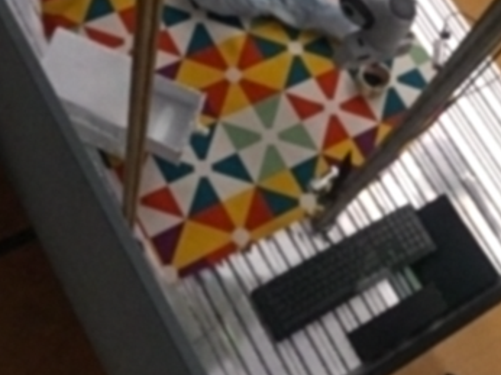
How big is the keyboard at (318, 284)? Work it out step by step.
Actual size ≈ 45.5 cm
Edges: (263, 317), (421, 223)
Size in pixels = sqrt((421 - 263)^2 + (317 - 223)^2) = 184 px
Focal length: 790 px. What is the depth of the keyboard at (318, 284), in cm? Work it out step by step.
Depth = focal length * actual size / size in pixels = 790 * 45.5 / 184 = 195.4 cm
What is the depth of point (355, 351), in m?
1.804
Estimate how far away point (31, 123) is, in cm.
127.8
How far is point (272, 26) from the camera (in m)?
2.122
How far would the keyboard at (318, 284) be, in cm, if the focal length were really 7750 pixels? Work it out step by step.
Depth = focal length * actual size / size in pixels = 7750 * 45.5 / 184 = 1916.4 cm
